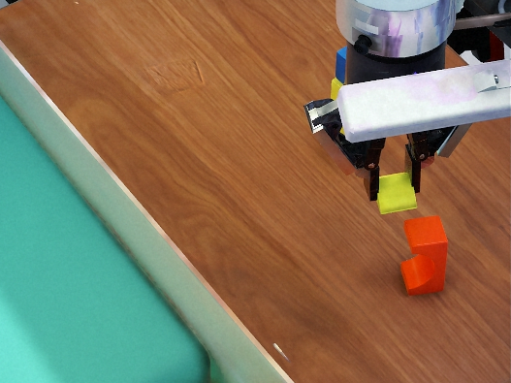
Query: How wide must the gripper open to fit around the yellow triangular block located at (391, 188)? (Unit: cm) Return JSON.
Result: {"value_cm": 3}
Query: From the yellow triangular block located at (391, 188), how far is the red arch block located at (430, 239)? (Unit: cm) Return JSON.
Result: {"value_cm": 5}
Query: please estimate depth for the yellow triangular block located at (391, 188)
(Unit: cm) Return JSON.
Result: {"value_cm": 187}
